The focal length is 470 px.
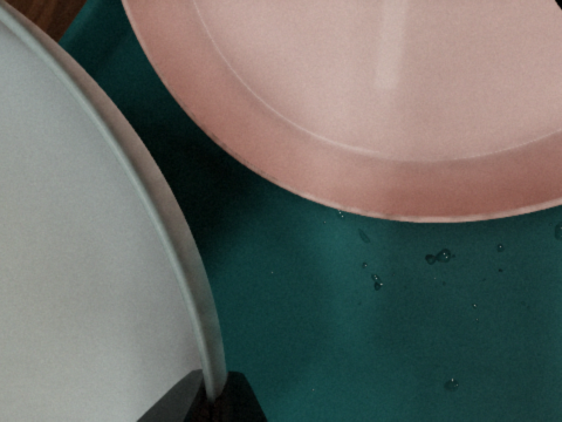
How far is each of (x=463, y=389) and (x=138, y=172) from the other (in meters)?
0.14

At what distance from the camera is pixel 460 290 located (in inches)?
6.15

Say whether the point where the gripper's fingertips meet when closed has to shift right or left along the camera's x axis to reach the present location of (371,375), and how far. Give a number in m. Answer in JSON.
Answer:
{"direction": "right", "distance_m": 0.046}

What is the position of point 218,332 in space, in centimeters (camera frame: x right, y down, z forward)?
(-1.2, 2.3, 8.9)

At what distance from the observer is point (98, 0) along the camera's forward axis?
0.17 metres

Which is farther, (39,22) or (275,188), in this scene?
(39,22)

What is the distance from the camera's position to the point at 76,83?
7.5 centimetres

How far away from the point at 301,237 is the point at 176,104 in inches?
2.81

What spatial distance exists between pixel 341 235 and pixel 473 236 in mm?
42

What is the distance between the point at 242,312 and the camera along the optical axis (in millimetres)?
188

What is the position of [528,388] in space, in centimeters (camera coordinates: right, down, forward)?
(7.8, 5.6, 15.4)

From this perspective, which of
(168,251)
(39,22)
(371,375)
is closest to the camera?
(168,251)

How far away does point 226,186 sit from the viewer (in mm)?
181

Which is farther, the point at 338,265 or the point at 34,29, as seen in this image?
the point at 338,265

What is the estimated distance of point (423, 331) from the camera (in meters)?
0.16

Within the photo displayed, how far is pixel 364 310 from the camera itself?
169 millimetres

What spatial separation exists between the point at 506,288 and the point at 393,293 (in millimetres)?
34

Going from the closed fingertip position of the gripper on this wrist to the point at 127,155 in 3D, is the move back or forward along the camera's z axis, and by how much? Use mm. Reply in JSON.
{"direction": "back", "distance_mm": 25}

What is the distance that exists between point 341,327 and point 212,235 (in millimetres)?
61

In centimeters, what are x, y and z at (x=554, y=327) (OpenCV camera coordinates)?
(8.3, 3.6, 14.8)

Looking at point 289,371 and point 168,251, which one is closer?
point 168,251

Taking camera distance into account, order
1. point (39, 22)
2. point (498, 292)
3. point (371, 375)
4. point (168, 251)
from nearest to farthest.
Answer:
point (168, 251), point (498, 292), point (371, 375), point (39, 22)

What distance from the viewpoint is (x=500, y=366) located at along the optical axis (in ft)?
0.51

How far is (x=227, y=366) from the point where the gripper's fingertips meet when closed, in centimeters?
9.9

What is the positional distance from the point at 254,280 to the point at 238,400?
0.10m

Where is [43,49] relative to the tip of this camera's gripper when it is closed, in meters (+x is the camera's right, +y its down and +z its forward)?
(-0.025, -0.067, -0.025)

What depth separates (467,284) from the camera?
0.15 metres
